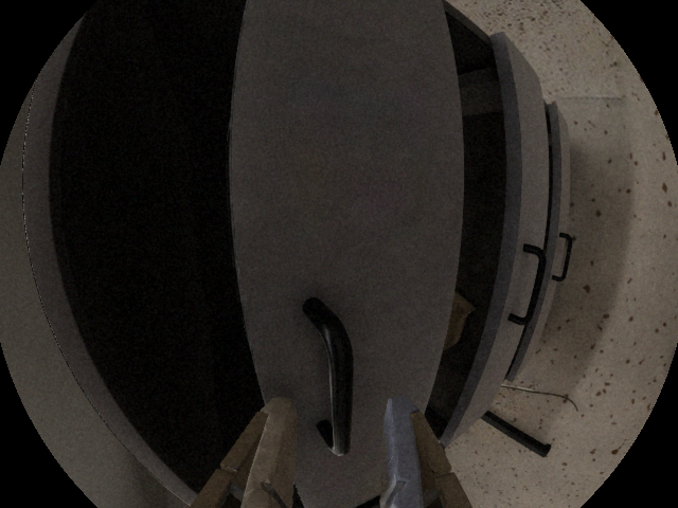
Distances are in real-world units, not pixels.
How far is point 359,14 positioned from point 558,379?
849 millimetres

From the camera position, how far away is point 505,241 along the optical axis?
207 millimetres

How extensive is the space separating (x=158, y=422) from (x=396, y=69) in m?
0.265

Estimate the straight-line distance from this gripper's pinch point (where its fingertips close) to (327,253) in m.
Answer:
0.068

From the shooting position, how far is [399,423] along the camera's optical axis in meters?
0.067

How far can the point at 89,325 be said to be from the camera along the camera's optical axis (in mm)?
68

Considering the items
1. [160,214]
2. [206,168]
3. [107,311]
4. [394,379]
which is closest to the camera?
[107,311]

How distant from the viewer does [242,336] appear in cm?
59.5

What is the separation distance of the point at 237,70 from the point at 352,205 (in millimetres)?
71

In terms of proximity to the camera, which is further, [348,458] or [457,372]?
[457,372]

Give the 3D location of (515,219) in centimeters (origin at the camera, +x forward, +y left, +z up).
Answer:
(19.3, -17.5, 3.4)

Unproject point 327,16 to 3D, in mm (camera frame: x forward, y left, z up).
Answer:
(70, 5, 106)

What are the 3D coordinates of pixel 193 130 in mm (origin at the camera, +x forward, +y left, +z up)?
(462, 356, 302)

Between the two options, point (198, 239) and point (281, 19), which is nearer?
point (281, 19)

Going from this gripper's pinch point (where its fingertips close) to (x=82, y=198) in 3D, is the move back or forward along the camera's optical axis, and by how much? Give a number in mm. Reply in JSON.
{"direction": "back", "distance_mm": 22}

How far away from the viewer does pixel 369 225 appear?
0.105 metres

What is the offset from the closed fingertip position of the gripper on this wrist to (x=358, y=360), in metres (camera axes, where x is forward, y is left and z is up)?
(0.029, -0.010, 0.010)

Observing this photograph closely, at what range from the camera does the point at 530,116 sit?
0.583ft

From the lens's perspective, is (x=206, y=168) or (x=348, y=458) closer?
(x=348, y=458)

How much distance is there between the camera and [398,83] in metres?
0.095

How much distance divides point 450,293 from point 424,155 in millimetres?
91

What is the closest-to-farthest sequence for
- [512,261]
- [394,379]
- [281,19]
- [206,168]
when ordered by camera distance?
[281,19] < [394,379] < [512,261] < [206,168]

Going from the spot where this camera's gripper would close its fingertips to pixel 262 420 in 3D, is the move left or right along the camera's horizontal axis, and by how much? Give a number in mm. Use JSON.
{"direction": "left", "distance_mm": 28}

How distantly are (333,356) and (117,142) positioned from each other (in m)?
0.193

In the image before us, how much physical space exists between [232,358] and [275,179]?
551 millimetres

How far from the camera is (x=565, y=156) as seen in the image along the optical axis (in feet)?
0.952

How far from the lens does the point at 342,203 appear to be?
96mm
